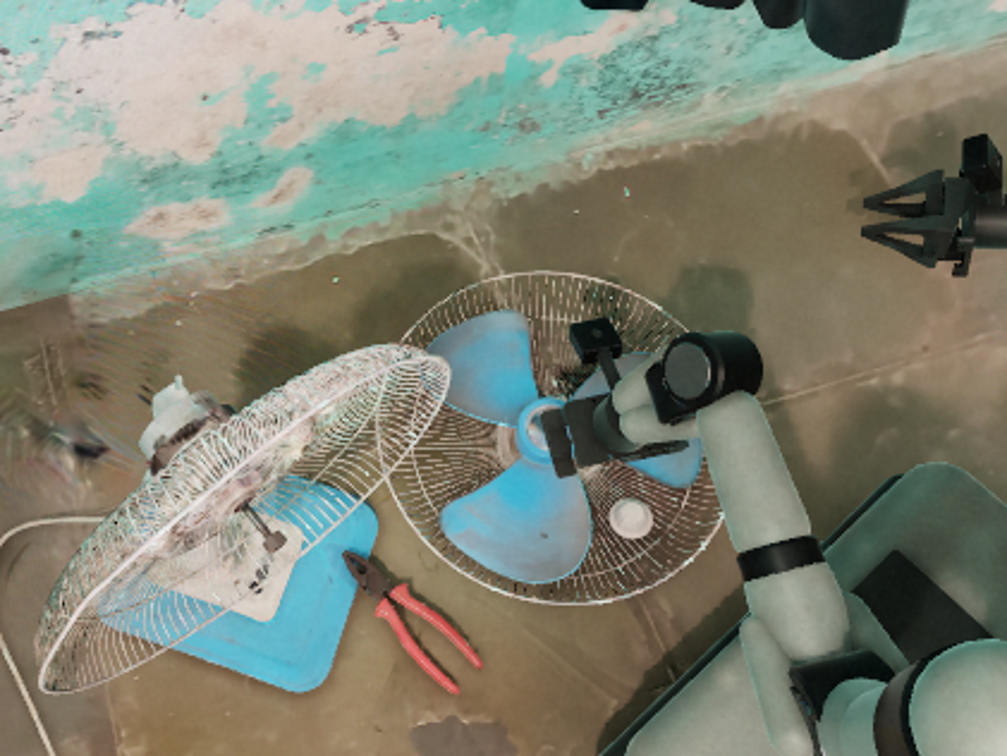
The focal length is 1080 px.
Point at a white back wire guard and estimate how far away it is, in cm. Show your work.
Location: (182, 527)
Endpoints: (37, 664), (427, 352)
Size in the image = sqrt((427 - 37)**2 + (664 - 352)**2) = 499 px
Actual size ~ 40.0 cm
Distance from the camera = focal length * actual size / size in the image = 1080 * 40.0 / 499 = 86.6 cm
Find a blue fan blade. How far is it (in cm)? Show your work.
Location: (536, 534)
Endpoints: (466, 320), (530, 583)
Size in the image = sqrt((530 - 466)**2 + (583 - 320)**2) = 271 px
Actual size ~ 33.4 cm
Distance from the camera = focal length * actual size / size in the image = 1080 * 33.4 / 271 = 133.1 cm
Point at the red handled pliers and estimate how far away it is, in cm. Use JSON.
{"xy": [379, 582], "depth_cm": 119.0}
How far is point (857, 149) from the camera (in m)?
1.516
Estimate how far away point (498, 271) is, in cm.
142.2
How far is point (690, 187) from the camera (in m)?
1.486
